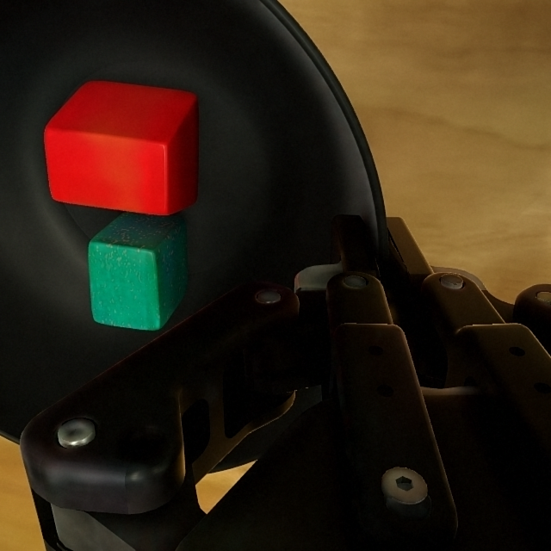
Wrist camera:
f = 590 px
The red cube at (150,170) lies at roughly 17.7 cm from the camera.
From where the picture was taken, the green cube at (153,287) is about 19.8 cm away.
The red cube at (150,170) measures 5.0 cm across.
